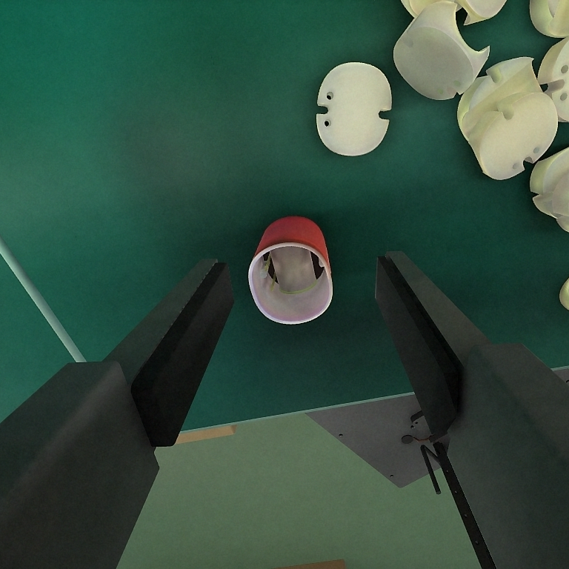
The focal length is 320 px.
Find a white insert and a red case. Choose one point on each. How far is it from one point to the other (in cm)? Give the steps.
White insert: pixel (362, 84), depth: about 10.4 cm
Red case: pixel (278, 275), depth: about 12.4 cm
Offset across the image: about 7.0 cm
Depth offset = 12.4 - 10.4 = 2.0 cm
Total distance = sqrt(offset across the image^2 + depth offset^2) = sqrt(7.0^2 + 2.0^2) = 7.3 cm
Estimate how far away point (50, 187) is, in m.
0.124
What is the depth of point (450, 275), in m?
0.144
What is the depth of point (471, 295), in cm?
14.9
